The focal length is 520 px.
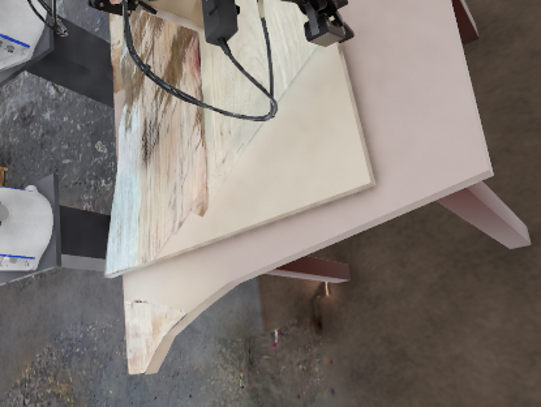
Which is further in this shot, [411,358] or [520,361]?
[411,358]

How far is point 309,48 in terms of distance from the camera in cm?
76.6

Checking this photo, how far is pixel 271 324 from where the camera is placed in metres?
1.69

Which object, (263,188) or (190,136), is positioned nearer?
(263,188)

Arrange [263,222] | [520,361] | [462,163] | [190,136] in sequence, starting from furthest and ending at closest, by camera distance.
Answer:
[520,361]
[190,136]
[263,222]
[462,163]

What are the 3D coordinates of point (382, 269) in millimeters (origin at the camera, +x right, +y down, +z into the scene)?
(322, 192, 1531)

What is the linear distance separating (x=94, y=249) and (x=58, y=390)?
1237mm

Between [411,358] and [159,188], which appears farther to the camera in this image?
[411,358]

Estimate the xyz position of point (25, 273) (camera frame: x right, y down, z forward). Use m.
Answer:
(-0.525, 0.149, 1.077)

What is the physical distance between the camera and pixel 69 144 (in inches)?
92.13

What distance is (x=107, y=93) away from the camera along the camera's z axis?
146.5cm

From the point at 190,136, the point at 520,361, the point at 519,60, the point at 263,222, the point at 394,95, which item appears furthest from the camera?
the point at 519,60

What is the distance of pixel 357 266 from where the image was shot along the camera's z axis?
5.157 feet

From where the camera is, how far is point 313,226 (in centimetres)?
73.1

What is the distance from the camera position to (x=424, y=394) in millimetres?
1408

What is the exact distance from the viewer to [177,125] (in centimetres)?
88.1

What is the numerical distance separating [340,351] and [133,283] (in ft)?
2.78

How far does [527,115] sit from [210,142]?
0.95 metres

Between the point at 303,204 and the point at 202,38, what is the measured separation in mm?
355

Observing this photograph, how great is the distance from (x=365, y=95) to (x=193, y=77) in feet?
1.00

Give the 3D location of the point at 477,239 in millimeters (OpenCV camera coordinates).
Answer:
(540, 96, 1413)

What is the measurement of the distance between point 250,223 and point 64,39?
841mm

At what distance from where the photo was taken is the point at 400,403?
1.44 meters
